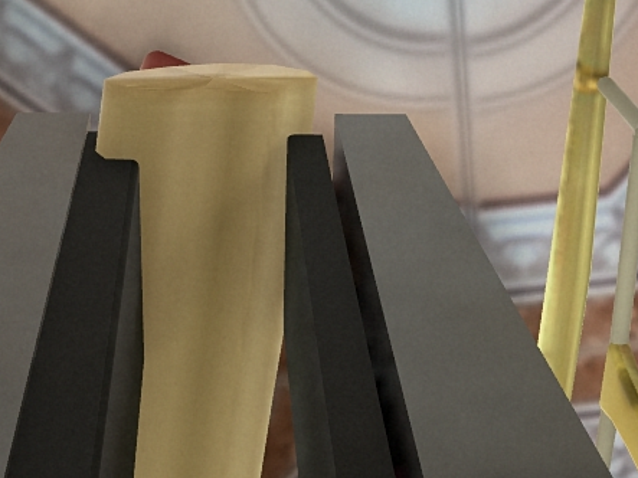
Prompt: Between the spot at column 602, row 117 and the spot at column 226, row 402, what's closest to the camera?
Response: the spot at column 226, row 402

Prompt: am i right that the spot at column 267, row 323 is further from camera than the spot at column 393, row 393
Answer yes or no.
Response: yes

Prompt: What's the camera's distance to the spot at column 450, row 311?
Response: 6.1 cm

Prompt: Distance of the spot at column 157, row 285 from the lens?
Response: 8.1 cm

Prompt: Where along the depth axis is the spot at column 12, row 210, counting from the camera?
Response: 7.0 cm

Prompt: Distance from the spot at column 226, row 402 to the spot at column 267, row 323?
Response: 0.5 cm

